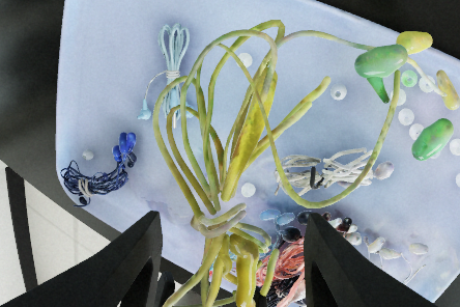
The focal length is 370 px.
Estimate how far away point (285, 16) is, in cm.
23.3
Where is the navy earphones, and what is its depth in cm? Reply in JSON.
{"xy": [124, 142], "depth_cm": 29.9}
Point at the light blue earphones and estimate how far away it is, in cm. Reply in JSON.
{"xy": [173, 44], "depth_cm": 26.0}
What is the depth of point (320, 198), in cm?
27.0
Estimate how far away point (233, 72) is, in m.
0.260
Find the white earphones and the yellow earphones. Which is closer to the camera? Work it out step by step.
White earphones: at (310, 173), depth ≈ 23.9 cm
Yellow earphones: at (218, 243), depth ≈ 10.0 cm
Compare the depths: 10.0 < 23.9
Answer: yellow earphones
